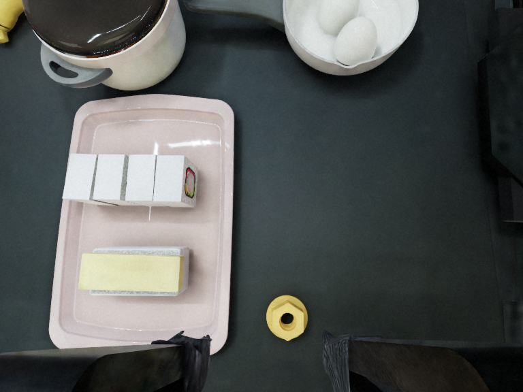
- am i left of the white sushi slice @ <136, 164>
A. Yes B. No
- B. No
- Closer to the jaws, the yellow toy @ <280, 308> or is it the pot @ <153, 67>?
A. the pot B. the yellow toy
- B. the yellow toy
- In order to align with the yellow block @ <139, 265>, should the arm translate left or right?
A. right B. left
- B. left
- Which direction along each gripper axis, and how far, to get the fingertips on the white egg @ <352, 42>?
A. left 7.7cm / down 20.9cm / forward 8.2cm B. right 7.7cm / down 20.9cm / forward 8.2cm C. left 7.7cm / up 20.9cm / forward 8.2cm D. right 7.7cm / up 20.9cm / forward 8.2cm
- D. right 7.7cm / up 20.9cm / forward 8.2cm
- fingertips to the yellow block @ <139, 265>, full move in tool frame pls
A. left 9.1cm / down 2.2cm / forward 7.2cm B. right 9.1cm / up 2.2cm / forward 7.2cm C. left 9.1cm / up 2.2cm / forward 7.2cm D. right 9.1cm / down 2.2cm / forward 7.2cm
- C. left 9.1cm / up 2.2cm / forward 7.2cm
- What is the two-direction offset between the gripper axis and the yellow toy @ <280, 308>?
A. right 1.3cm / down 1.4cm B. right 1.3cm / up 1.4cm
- A. right 1.3cm / down 1.4cm
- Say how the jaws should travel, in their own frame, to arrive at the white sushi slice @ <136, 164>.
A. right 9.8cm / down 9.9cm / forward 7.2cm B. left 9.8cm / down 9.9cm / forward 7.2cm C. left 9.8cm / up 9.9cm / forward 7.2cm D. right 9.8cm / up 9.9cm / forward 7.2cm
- C. left 9.8cm / up 9.9cm / forward 7.2cm
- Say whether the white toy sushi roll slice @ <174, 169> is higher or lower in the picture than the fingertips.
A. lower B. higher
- B. higher
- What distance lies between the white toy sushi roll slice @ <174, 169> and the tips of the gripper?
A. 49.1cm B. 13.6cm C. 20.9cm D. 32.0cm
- B. 13.6cm
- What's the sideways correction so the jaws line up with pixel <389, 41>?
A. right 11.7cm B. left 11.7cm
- A. right 11.7cm
